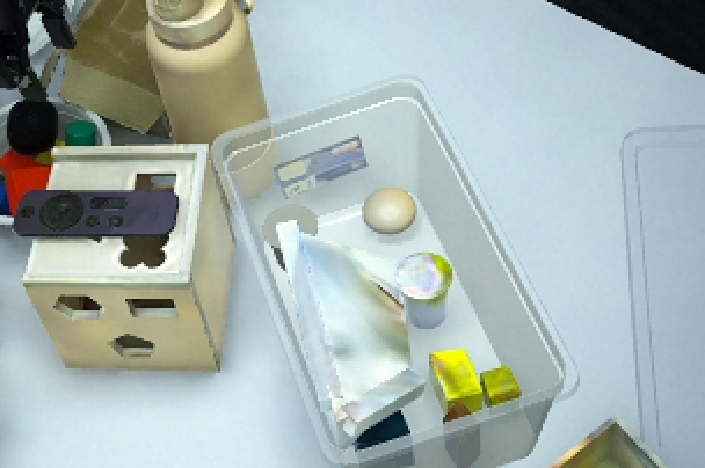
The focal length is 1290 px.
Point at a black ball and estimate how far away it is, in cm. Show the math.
Location: (35, 121)
Opposite edges: (6, 127), (57, 127)
Span in the image = 57 - 6 = 51 px
True span ≈ 4.8 cm
Depth = focal length · true span / span in the image = 1290 · 4.8 / 51 = 121.4 cm
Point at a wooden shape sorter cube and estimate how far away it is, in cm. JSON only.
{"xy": [154, 320], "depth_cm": 106.7}
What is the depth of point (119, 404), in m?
1.121
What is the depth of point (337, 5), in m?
1.369
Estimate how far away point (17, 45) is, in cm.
105.1
